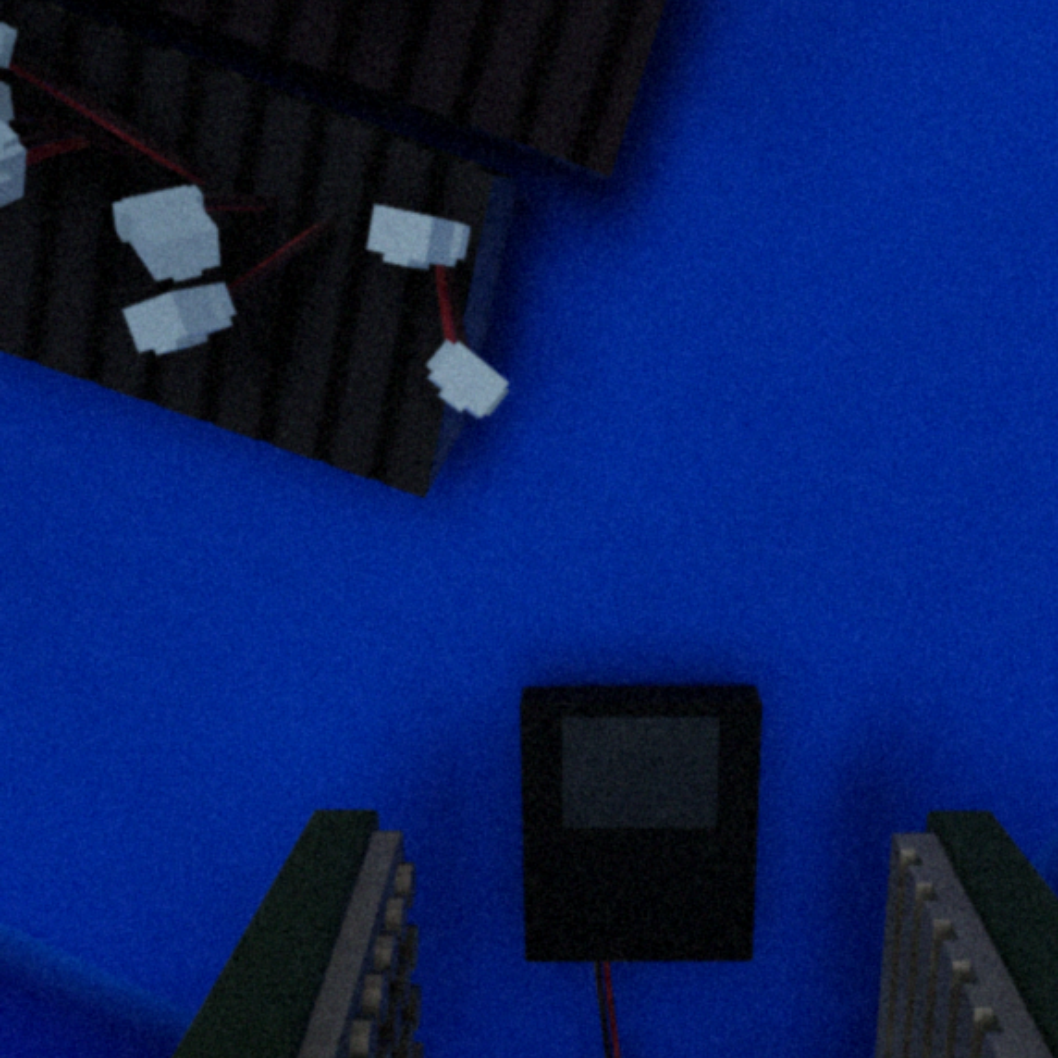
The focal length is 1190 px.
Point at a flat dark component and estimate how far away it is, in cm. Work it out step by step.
Position in the image: (622, 775)
Endpoints: (523, 898), (754, 898)
Apparent size = 754 - 523 = 231 px
Physical size ≈ 2.5 cm
Depth = focal length × physical size / apparent size = 1190 × 2.5 / 231 = 12.9 cm
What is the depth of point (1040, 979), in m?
0.069
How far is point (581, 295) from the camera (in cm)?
11.7
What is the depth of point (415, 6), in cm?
8.1
